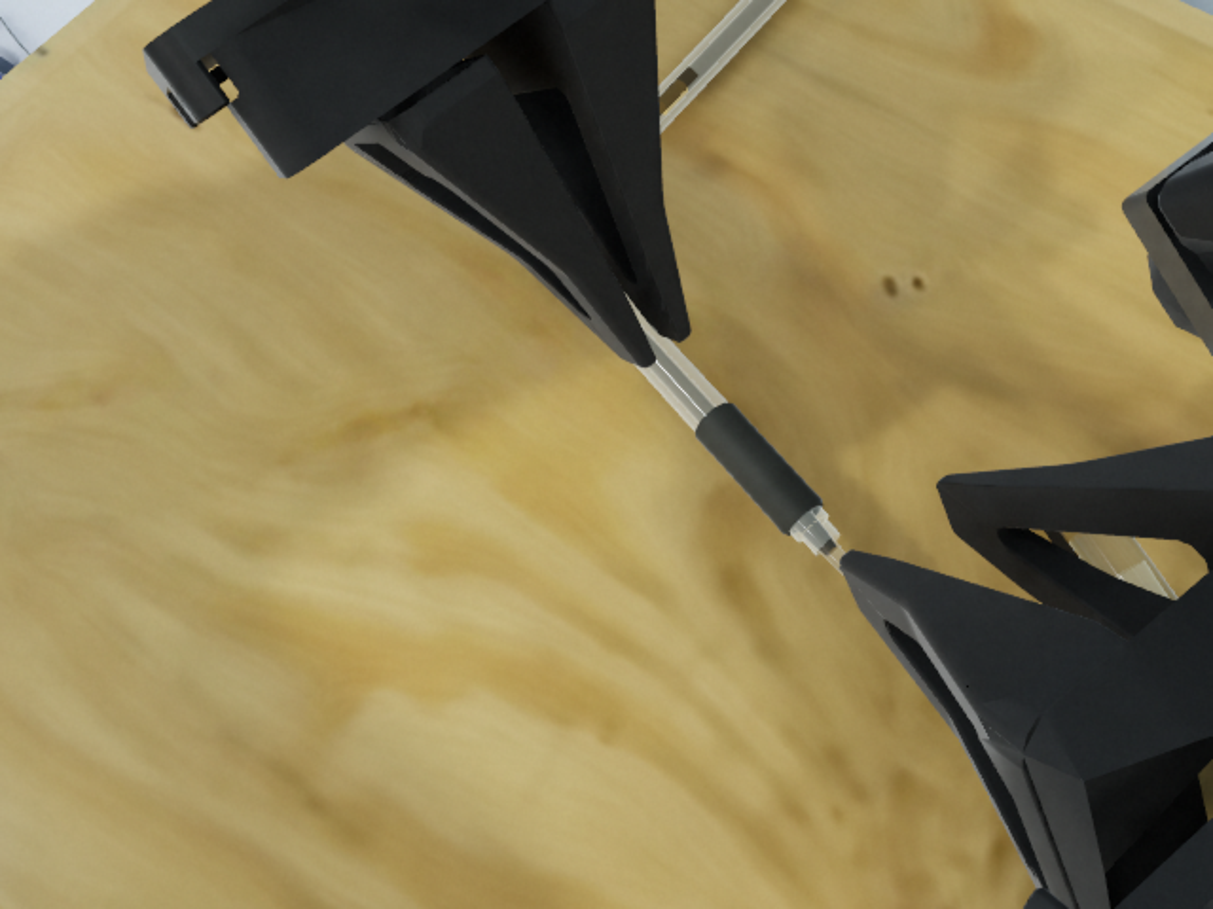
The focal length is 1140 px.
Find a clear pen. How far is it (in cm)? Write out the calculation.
Location: (681, 385)
Endpoints: (703, 445), (740, 410)
Span in pixels = sqrt((740 - 703)**2 + (445 - 410)**2) = 51 px
True span ~ 1.1 cm
Distance from the camera = focal length * true span / span in pixels = 1140 * 1.1 / 51 = 24.6 cm
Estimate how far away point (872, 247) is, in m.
0.307
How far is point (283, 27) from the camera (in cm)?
17.6
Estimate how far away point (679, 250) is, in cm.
30.9
